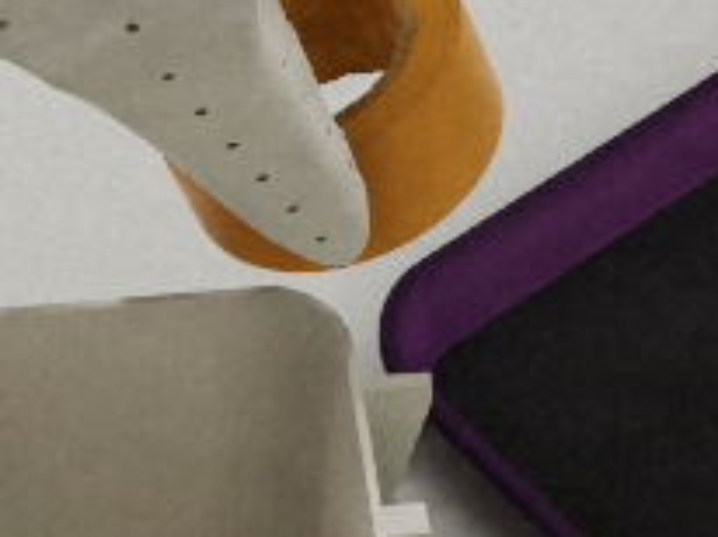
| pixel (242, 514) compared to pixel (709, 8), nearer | Pixel (242, 514) |
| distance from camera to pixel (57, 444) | 54.5 centimetres |
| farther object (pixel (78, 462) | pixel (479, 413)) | Pixel (479, 413) |
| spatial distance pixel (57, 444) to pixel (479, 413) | 11.6 centimetres |
